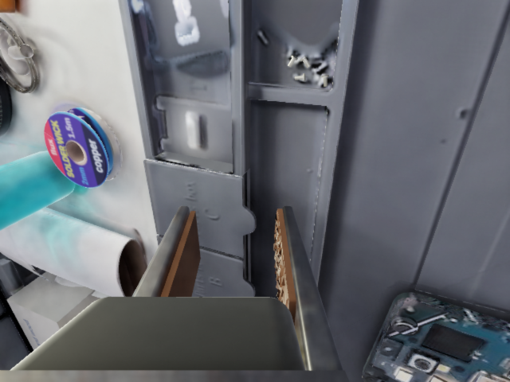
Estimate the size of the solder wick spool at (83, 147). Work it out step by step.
Physical span ≈ 3.9 cm
Opposite edges: (66, 112), (102, 184)
Apparent span = √((102 − 66)² + (184 − 112)²) = 80 px
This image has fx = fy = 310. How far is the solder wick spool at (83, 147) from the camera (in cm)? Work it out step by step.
Distance from the camera = focal length × physical span / apparent span = 310 × 3.9 / 80 = 15.1 cm
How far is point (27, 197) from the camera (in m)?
0.162
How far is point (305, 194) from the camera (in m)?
0.131
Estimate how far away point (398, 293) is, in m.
0.135
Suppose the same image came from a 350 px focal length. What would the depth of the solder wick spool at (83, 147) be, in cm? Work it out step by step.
Distance from the camera = focal length × physical span / apparent span = 350 × 3.9 / 80 = 17.1 cm
